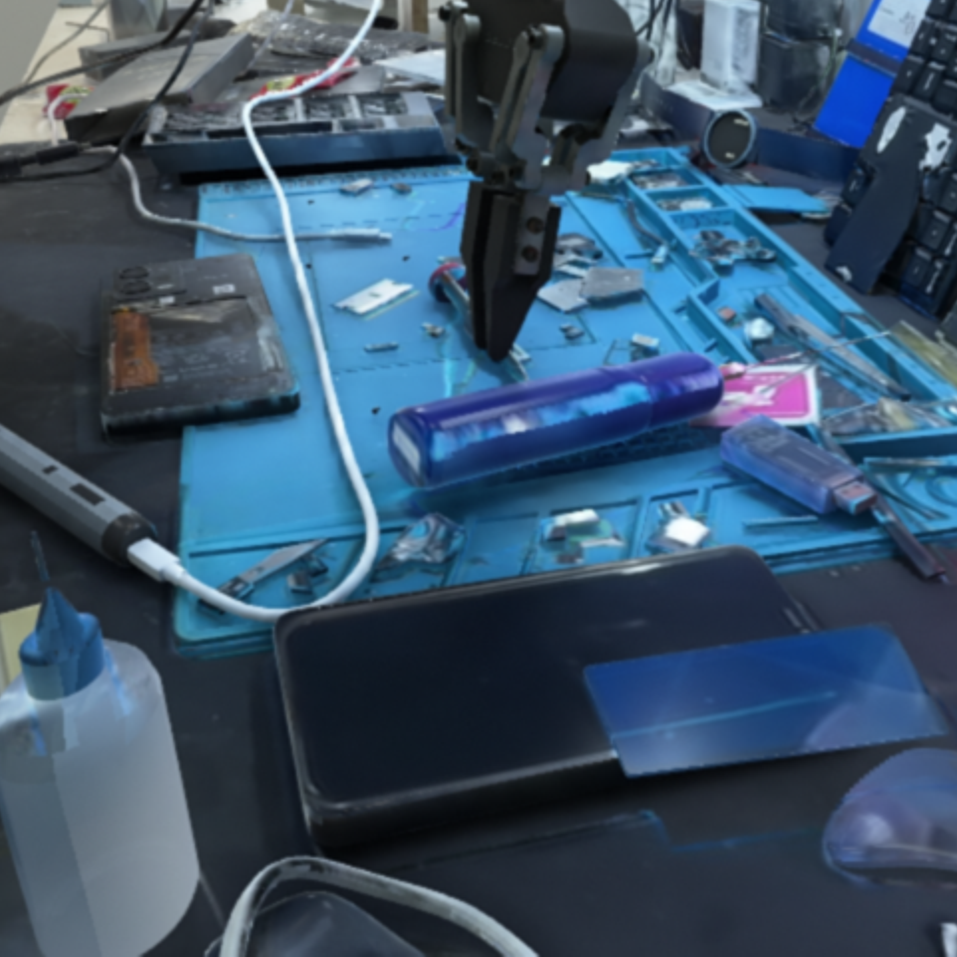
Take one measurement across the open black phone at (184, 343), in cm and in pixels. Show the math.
Physical span ≈ 7.6 cm
Edge pixels: (99, 355), (278, 331)
Span in the image = sqrt((278 - 99)^2 + (355 - 331)^2) = 181 px
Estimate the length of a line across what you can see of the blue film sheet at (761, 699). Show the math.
Physical span ≈ 8.6 cm
Edge pixels: (605, 722), (920, 677)
Span in the image = sqrt((920 - 605)^2 + (722 - 677)^2) = 318 px
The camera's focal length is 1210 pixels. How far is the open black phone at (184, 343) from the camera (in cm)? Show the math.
Distance = focal length * physical span / span in the image = 1210 * 7.6 / 181 = 50.8 cm
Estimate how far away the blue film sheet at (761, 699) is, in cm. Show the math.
Distance = focal length * physical span / span in the image = 1210 * 8.6 / 318 = 32.7 cm
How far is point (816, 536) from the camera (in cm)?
40.2
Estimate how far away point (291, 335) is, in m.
0.556
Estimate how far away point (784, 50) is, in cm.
87.7
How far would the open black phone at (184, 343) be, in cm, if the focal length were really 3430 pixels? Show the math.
Distance = focal length * physical span / span in the image = 3430 * 7.6 / 181 = 144.0 cm
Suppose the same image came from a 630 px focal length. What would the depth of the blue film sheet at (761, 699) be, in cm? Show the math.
Distance = focal length * physical span / span in the image = 630 * 8.6 / 318 = 17.0 cm
